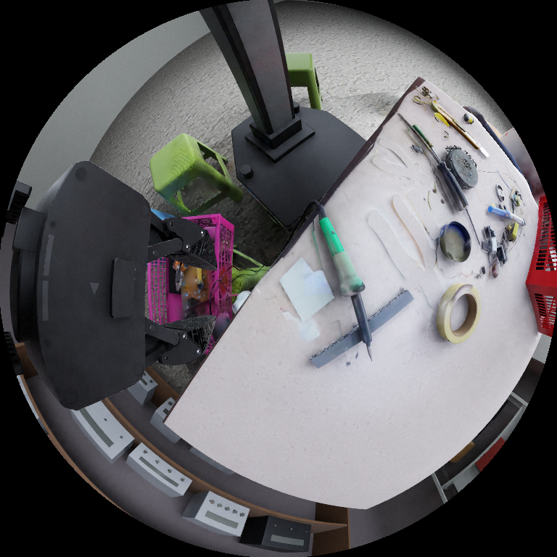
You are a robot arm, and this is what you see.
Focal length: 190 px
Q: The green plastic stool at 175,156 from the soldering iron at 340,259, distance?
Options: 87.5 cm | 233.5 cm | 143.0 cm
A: 87.5 cm
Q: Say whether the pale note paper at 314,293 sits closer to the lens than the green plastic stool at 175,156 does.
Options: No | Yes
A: Yes
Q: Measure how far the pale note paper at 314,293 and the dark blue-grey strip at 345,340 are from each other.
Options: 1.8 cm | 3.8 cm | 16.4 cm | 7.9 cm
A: 7.9 cm
